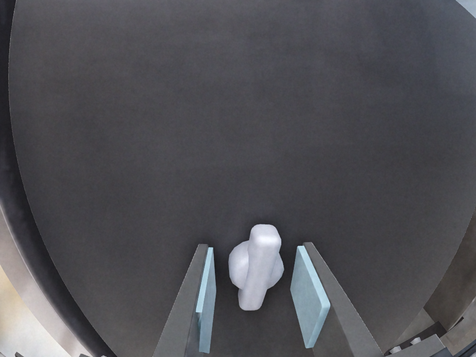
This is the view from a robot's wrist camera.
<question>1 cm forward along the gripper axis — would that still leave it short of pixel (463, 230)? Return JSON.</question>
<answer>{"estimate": true}</answer>
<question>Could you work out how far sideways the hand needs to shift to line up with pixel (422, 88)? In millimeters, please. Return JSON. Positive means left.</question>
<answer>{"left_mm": -92}</answer>
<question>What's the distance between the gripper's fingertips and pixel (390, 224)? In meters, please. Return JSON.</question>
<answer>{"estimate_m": 0.087}</answer>
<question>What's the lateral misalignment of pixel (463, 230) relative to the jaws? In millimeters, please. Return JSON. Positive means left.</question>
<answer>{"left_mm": -213}</answer>
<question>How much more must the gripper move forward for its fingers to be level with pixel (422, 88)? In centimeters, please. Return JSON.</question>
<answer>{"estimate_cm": 1.0}</answer>
